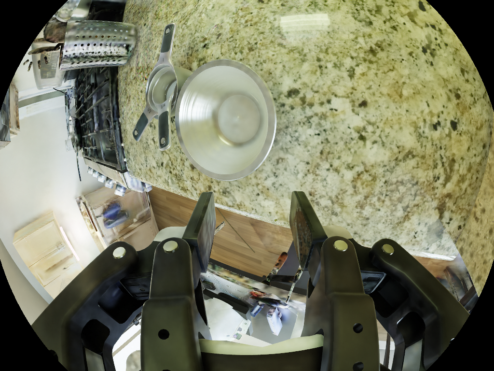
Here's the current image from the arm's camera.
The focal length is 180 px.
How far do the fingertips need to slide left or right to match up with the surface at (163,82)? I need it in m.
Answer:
0.139 m to the left.
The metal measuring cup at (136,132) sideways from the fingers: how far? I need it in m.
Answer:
0.187 m to the left.
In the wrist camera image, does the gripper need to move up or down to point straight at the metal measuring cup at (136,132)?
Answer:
Up.
